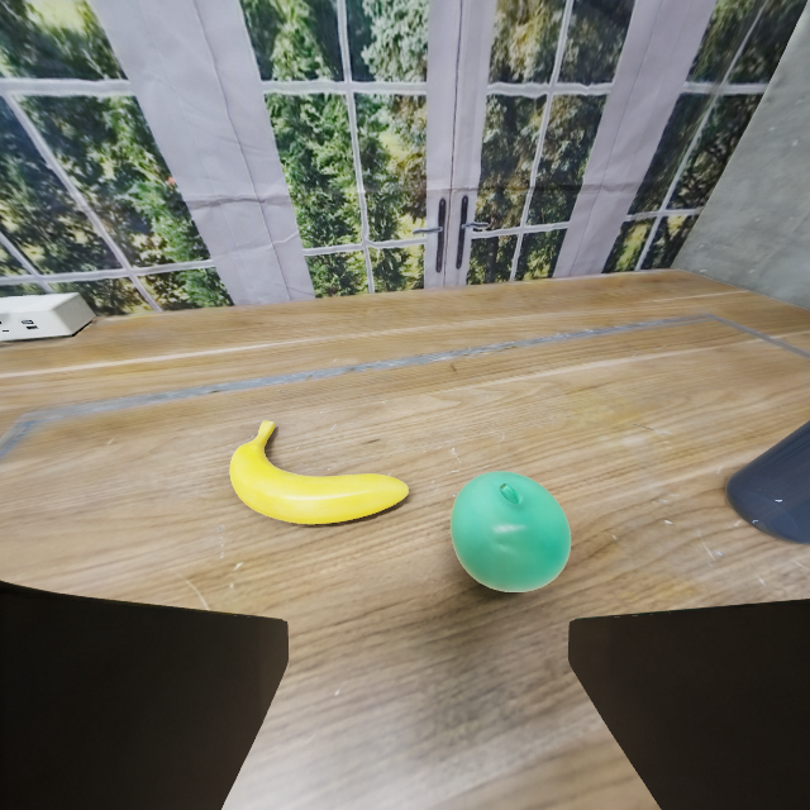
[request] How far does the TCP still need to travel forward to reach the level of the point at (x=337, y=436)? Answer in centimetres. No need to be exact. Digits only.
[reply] 22
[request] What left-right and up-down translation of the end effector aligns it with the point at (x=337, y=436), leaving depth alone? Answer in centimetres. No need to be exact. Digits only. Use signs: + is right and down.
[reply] [-8, -2]
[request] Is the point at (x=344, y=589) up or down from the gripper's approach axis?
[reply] down
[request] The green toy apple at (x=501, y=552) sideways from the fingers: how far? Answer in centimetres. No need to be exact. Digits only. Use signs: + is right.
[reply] +4
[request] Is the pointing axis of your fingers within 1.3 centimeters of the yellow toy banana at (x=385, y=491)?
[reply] no
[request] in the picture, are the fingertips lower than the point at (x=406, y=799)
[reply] no
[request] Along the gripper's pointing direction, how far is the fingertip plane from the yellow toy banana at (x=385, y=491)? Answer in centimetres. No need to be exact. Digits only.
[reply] 14
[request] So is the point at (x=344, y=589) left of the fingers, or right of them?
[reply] left
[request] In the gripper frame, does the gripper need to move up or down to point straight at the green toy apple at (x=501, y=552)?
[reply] down
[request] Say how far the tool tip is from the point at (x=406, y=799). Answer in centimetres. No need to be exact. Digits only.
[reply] 13
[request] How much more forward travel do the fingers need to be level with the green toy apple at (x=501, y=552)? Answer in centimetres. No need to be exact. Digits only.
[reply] 7
